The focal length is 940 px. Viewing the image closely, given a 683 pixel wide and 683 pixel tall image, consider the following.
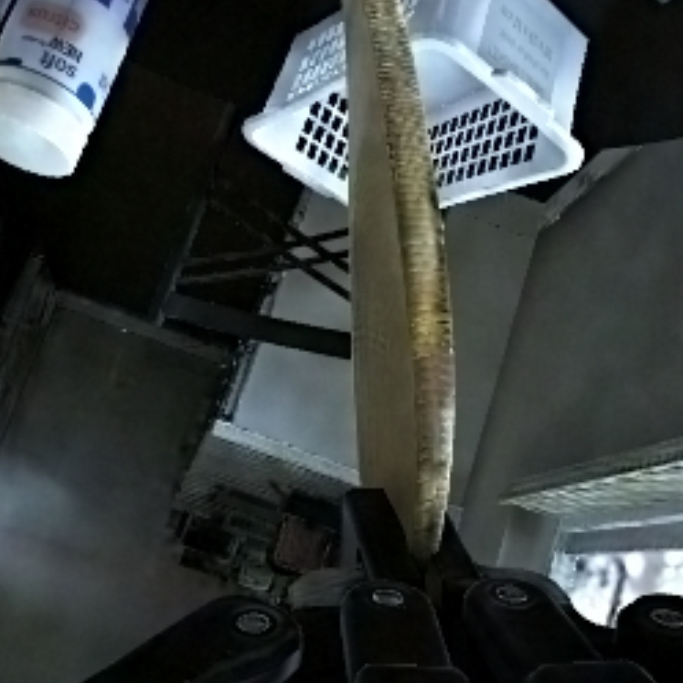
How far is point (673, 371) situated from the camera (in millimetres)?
1587

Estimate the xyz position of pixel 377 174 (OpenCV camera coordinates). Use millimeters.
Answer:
(6, -31, 176)

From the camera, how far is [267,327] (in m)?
1.533

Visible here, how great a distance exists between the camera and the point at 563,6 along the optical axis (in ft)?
2.607

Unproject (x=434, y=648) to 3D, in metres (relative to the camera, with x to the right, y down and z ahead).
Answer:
(0.011, 0.036, 0.111)

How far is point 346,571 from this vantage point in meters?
0.139

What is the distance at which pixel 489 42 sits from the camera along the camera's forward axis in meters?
0.734

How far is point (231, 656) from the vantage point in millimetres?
108

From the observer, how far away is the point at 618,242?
2.030 metres

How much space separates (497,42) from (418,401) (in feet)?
2.161

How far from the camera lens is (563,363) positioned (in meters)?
2.075
